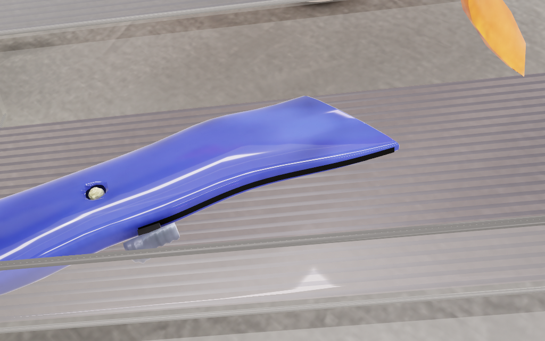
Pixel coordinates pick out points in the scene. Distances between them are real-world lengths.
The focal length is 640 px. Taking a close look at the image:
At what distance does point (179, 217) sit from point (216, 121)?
31 millimetres

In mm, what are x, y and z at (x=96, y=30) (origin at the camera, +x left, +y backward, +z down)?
(85, -310, -68)

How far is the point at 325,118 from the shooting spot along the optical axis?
18.2 cm

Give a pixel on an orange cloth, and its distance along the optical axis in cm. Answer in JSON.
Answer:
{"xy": [482, 15], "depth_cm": 15.1}

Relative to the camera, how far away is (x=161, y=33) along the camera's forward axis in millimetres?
301

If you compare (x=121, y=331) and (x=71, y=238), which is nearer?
(x=71, y=238)

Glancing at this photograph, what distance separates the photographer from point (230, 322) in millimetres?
205

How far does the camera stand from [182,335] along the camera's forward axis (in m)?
0.20

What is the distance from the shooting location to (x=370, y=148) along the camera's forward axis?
17.5 cm

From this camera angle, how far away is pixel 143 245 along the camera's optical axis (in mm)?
162

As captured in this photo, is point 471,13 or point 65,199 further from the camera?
point 65,199

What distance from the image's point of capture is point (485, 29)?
0.15 m

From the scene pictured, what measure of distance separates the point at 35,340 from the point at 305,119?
0.12 metres

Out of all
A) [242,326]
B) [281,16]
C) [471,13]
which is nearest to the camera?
[471,13]

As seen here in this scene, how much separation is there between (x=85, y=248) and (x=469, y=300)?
0.12m

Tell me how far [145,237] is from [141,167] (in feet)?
0.07

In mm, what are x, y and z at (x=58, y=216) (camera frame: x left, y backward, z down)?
(56, -167, 12)

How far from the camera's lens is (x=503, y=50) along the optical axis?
0.519 ft
